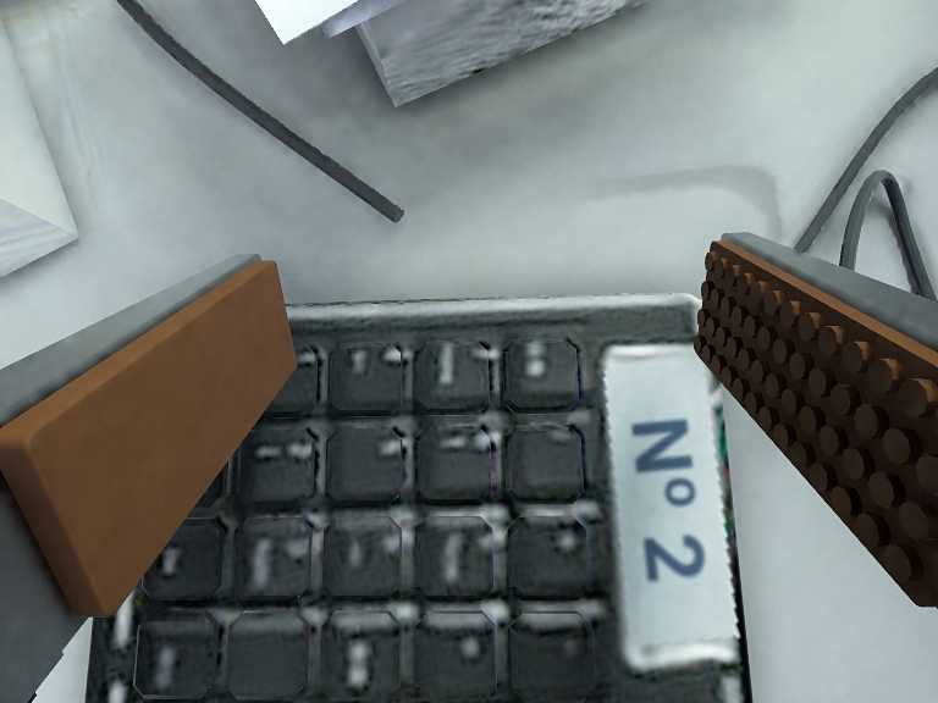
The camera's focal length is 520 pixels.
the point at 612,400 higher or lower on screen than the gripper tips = lower
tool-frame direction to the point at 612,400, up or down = down
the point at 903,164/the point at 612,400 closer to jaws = point at 612,400
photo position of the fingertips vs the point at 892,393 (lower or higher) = higher
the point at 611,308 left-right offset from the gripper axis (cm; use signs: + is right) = 2.8
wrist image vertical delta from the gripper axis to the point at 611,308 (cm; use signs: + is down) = 1.0
